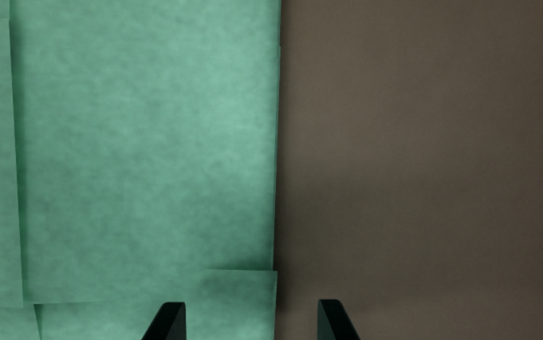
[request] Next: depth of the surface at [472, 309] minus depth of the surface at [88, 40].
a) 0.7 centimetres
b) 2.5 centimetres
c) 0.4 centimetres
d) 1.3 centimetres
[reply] b)
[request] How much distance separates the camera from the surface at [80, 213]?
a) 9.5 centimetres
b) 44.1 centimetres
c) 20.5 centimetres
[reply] a)
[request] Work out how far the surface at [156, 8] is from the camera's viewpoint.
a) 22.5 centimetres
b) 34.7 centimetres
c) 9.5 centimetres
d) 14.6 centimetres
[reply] c)
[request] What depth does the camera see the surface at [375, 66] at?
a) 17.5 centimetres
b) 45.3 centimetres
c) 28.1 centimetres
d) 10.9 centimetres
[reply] d)
